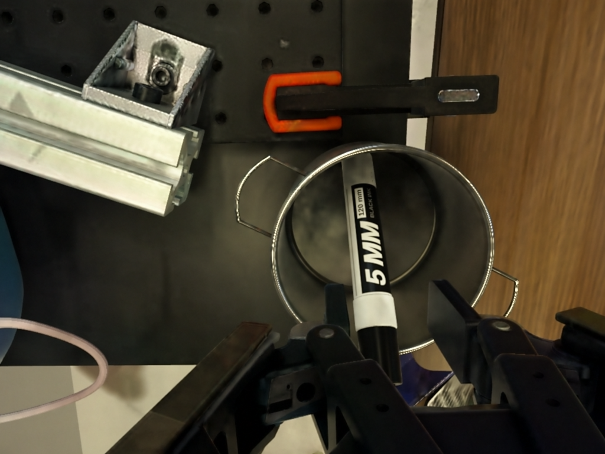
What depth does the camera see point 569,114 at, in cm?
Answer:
Approx. 26.1 centimeters
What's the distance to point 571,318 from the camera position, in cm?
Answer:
Approx. 11.4 centimeters
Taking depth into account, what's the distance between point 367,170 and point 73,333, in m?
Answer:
Approx. 0.207 meters
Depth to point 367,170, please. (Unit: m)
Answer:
Approx. 0.214 meters
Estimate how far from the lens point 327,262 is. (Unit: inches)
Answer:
Approx. 9.8 inches
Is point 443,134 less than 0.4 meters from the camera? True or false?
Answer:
True
